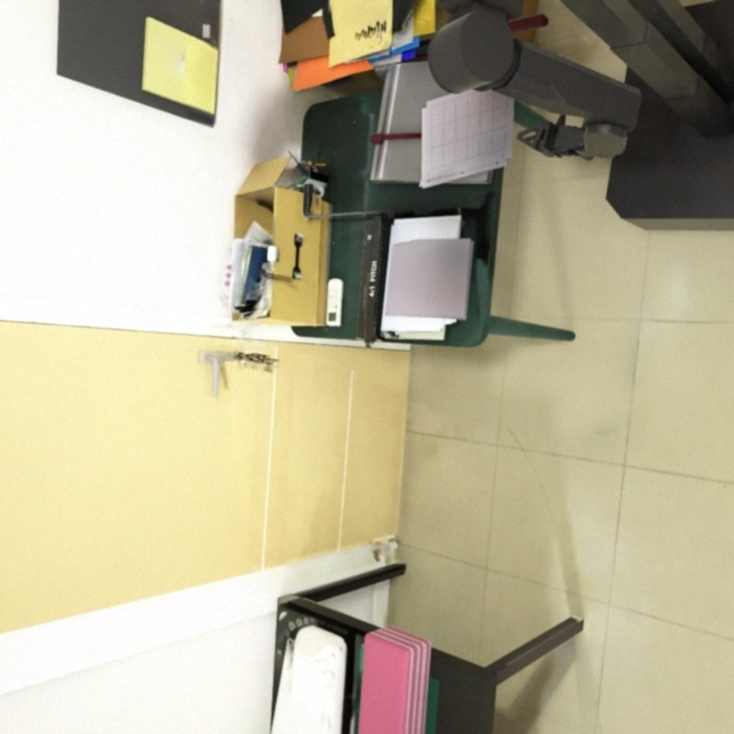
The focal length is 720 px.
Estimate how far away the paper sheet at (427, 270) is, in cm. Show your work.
Real size ≈ 22.0 cm
Edges: (426, 316), (429, 239)
Size in the image = √((429 − 426)² + (316 − 239)²) = 77 px
Depth = focal length × real size / size in the image = 720 × 22.0 / 77 = 205.7 cm
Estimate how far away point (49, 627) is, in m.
2.016
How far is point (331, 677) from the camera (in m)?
2.331
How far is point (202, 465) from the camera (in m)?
2.328
